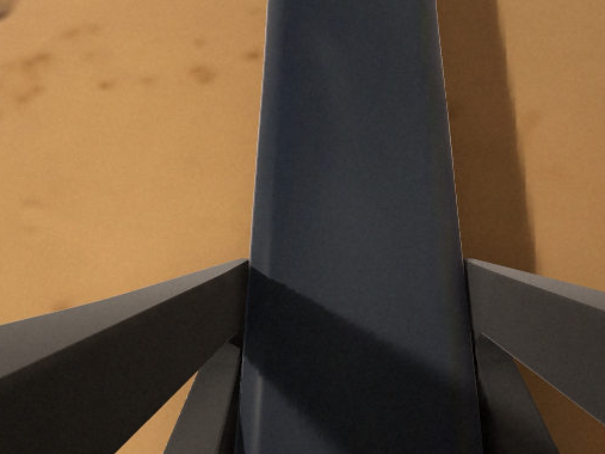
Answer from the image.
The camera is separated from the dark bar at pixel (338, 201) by 2.5in.
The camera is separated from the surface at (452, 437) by 2.0in.
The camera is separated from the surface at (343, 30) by 3.0in.
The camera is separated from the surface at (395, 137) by 2.7in.
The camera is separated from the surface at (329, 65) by 2.9in.
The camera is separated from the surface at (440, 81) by 2.8in.
